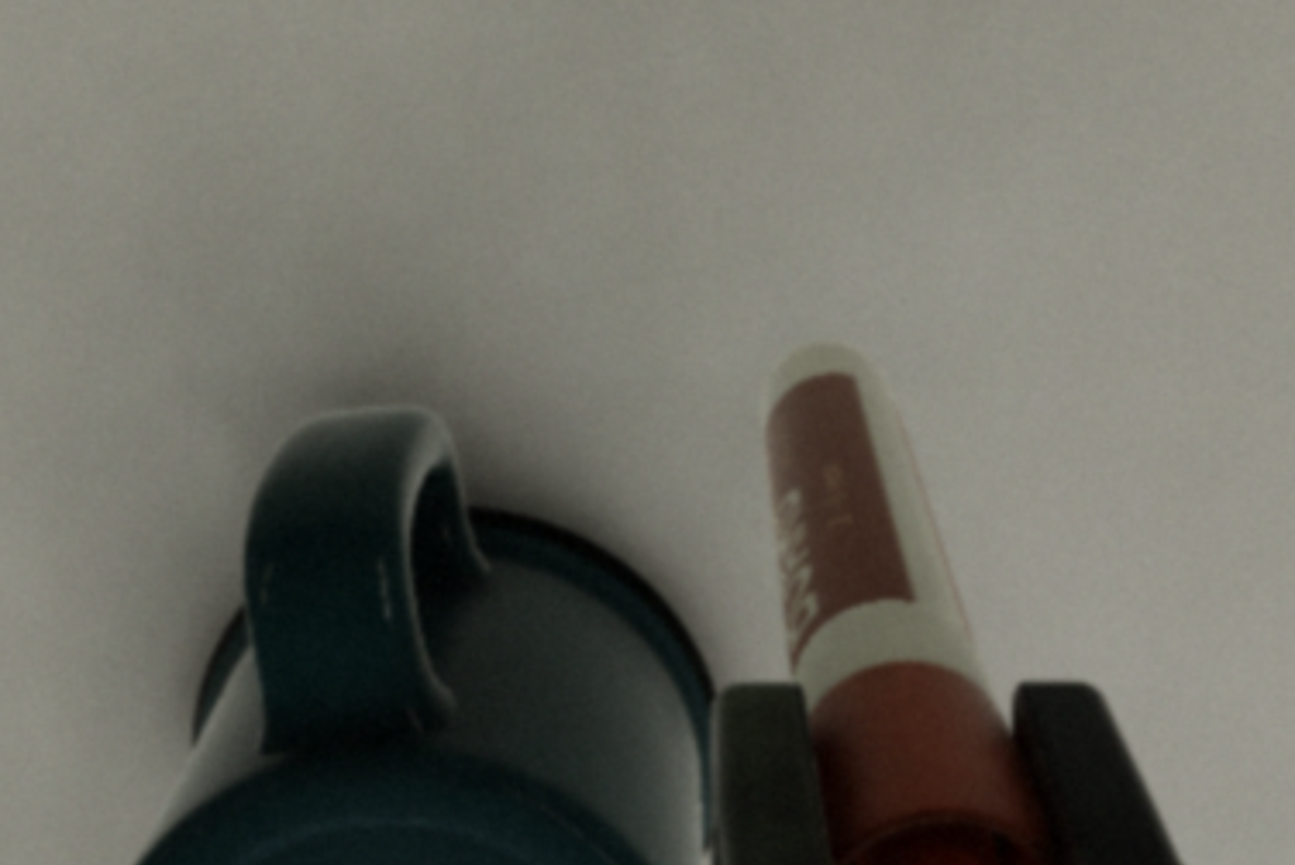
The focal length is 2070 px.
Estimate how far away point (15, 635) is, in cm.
40.1
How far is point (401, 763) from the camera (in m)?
0.304
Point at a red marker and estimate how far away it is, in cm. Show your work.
Position in the image: (855, 539)
Opposite edges: (778, 565), (932, 512)
Span in the image = √((932 − 778)² + (565 − 512)²) = 163 px
True span ≈ 1.7 cm
Distance from the camera = focal length × true span ÷ span in the image = 2070 × 1.7 ÷ 163 = 21.6 cm
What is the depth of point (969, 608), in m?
0.397
